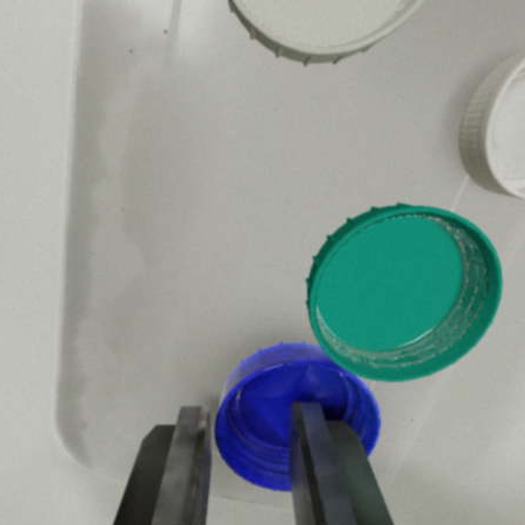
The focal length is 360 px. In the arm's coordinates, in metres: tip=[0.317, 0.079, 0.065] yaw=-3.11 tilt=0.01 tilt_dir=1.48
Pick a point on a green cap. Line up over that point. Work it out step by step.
Green cap: pixel (419, 262)
Going straight down, the gripper lands at: (251, 401)
Gap right in the picture ≈ 0.039 m
Gap up in the picture ≈ 0.041 m
Picture right, in the arm's axes = (cos(yaw), sin(yaw)) = (cos(-3.11), sin(-3.11)) = (-1.000, -0.032)
Picture up, in the arm's axes = (-sin(yaw), cos(yaw)) = (0.032, -1.000)
Move = gap right · picture right + gap up · picture up = 0.039 · (-1.000, -0.032) + 0.041 · (0.032, -1.000) = (-0.038, -0.042) m
New position = tip + move = (0.317, 0.079) + (-0.038, -0.042) = (0.279, 0.037) m
Length of the move = √((-0.038)² + (-0.042)²) = 0.057 m
Already lined up (within 0.02 m)? 0.057 ≥ 0.02, so no
